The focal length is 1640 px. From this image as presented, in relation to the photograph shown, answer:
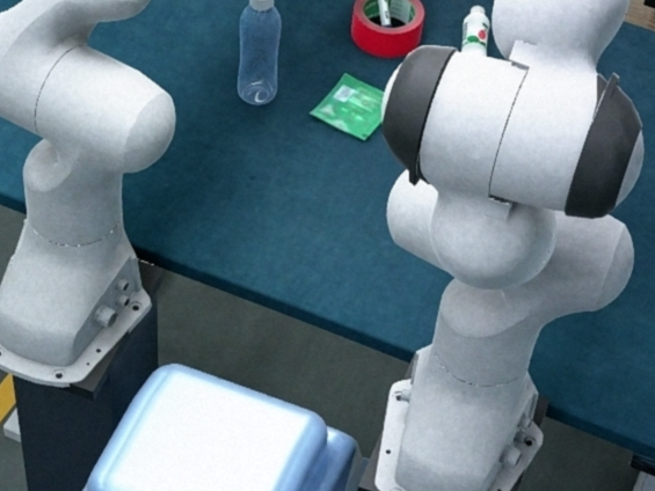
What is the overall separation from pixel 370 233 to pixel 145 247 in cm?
29.0

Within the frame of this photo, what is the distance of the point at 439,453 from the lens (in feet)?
5.94

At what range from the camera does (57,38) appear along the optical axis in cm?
172.1

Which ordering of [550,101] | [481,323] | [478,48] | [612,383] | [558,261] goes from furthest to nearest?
[478,48]
[612,383]
[481,323]
[558,261]
[550,101]

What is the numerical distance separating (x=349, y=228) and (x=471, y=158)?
803 mm

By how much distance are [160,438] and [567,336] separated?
20.79 inches

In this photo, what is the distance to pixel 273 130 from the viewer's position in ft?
7.31

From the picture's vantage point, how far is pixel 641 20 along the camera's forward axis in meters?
2.59

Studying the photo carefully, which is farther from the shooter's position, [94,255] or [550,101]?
[94,255]

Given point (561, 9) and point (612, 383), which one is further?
point (612, 383)

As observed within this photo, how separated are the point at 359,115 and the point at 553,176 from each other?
95.1cm

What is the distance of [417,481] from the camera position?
1.83 metres

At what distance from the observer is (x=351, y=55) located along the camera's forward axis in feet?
7.66

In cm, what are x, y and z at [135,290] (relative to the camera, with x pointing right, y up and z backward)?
(-23.5, -5.5, -200.3)

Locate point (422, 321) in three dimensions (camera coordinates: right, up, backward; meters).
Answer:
(0.118, -0.094, -2.033)

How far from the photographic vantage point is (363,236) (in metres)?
2.12

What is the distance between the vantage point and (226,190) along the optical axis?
7.058 feet
